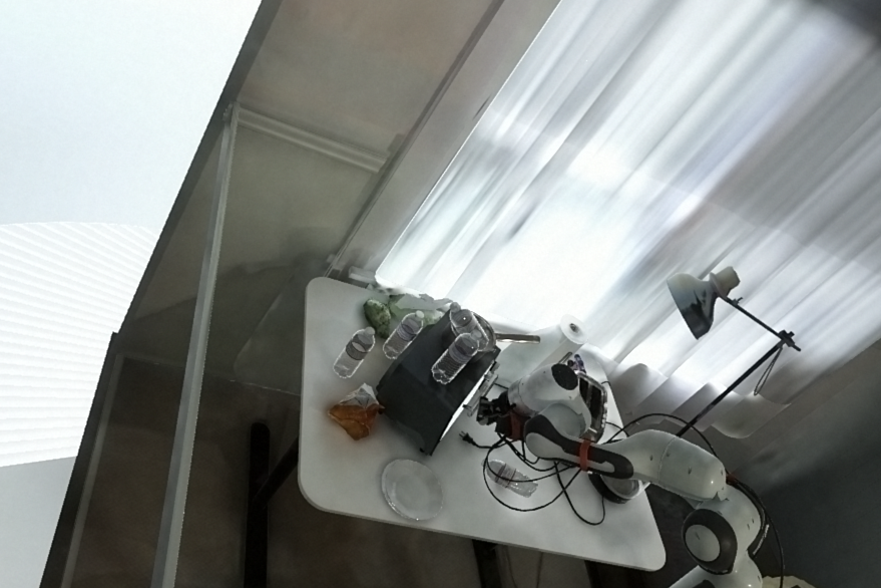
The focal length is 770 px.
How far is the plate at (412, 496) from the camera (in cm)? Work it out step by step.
Actual span ≈ 16.9 cm
Opposite edges: (390, 467), (437, 513)
Span in the image = sqrt((437 - 390)^2 + (513 - 467)^2) = 66 px
Depth = focal length * actual span / span in the image = 770 * 16.9 / 66 = 197.2 cm
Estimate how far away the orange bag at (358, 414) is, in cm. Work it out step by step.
Actual span ≈ 11.8 cm
Opposite edges: (342, 428), (376, 400)
Span in the image = sqrt((376 - 342)^2 + (428 - 400)^2) = 44 px
Depth = focal length * actual span / span in the image = 770 * 11.8 / 44 = 206.5 cm
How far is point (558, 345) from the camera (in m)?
2.467
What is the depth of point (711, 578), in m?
1.540
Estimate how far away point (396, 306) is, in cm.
254.8
